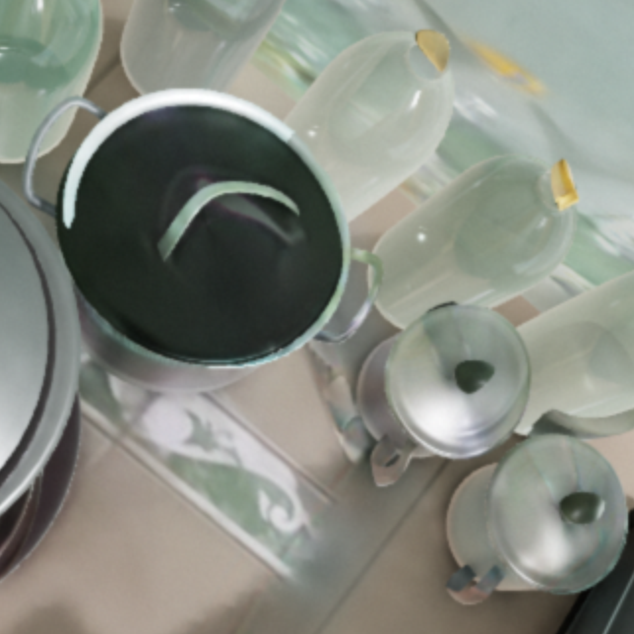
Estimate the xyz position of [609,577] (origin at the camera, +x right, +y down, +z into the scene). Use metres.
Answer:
(0.228, 0.203, 1.077)

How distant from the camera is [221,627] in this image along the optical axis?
1.064 m

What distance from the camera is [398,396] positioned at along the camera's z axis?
100.4 cm

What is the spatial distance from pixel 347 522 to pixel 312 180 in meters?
0.281

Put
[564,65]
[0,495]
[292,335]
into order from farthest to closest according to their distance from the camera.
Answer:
1. [292,335]
2. [564,65]
3. [0,495]

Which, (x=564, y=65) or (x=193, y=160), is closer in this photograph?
(x=564, y=65)

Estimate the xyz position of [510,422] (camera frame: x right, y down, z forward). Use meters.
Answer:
(0.143, 0.078, 1.032)

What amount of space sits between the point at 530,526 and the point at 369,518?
14.7 cm

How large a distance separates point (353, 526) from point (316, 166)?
0.293 meters

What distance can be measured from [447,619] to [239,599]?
17.2 centimetres

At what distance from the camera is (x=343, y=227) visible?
99.5 cm

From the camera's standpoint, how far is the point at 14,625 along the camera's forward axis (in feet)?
3.359

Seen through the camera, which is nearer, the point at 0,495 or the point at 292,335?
the point at 0,495

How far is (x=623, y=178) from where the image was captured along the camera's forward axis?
0.948 metres

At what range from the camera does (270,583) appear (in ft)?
3.546

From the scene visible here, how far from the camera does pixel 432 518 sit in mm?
1127

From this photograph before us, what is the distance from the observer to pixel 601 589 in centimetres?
107.4
